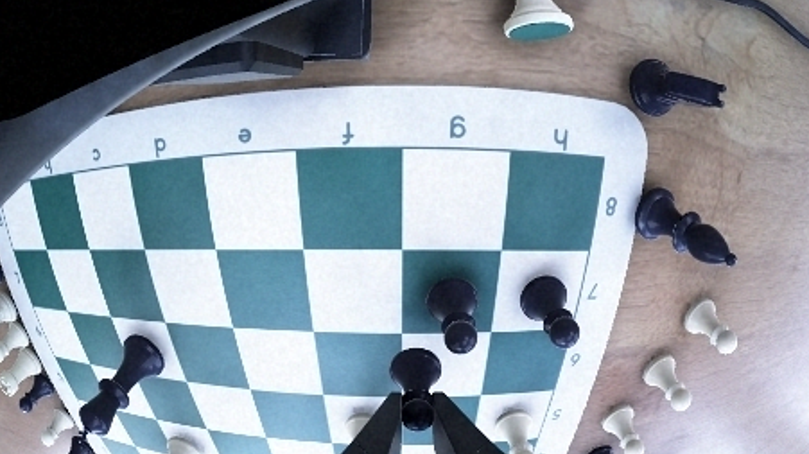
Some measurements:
Find the left/right offset of the dark blue knight @ [655, 78] relative to the tips of the gripper. [mm]
Answer:
84 millimeters right
What's the horizontal offset of the black cable @ [766, 11] from the tool tip in this view? [mm]
Answer:
162 millimeters right
Given the gripper's current pointing direction, how far ahead of the fingertips is the dark blue knight @ [655, 78]? [mm]
Answer:
23 millimeters
Determine if the end effector, advanced 58 millimeters along its pointing direction, would still be short of the black cable @ [766, 11]. Yes or no?
Answer:
no
